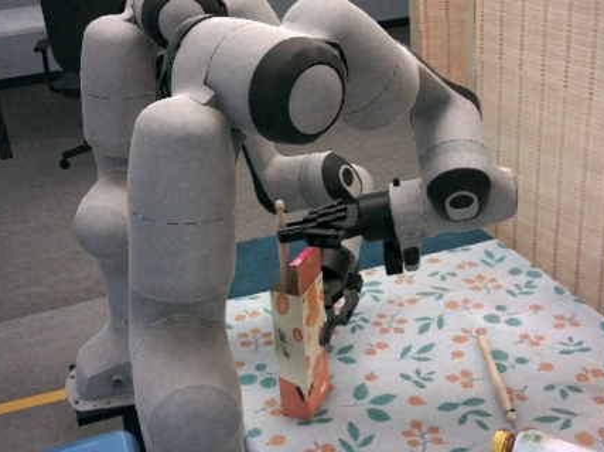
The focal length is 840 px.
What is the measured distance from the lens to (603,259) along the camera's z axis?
172.8cm

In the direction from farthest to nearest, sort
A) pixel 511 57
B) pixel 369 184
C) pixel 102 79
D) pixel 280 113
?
pixel 511 57 > pixel 369 184 > pixel 102 79 > pixel 280 113

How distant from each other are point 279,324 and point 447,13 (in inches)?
54.92

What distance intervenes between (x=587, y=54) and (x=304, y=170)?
2.068 ft

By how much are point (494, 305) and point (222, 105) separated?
38.53 inches

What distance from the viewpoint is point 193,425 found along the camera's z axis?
815mm

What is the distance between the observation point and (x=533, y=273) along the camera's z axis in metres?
1.74

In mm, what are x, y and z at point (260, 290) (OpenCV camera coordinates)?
(-87, 136, 1775)

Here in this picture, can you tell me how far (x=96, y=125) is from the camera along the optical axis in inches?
49.56

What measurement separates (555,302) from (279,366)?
61.2cm

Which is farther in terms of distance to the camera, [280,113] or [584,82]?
[584,82]

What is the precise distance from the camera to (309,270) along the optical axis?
128.9cm

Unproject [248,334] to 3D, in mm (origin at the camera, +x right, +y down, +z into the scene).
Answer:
(-104, 209, 1619)

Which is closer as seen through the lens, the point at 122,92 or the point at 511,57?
the point at 122,92

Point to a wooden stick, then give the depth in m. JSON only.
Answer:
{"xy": [285, 256], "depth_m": 1.272}

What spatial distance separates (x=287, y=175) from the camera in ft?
4.72

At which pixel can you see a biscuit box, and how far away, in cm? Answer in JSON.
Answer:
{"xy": [290, 331], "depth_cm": 130.0}

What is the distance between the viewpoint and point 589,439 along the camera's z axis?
4.157ft

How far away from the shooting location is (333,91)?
79.0 cm
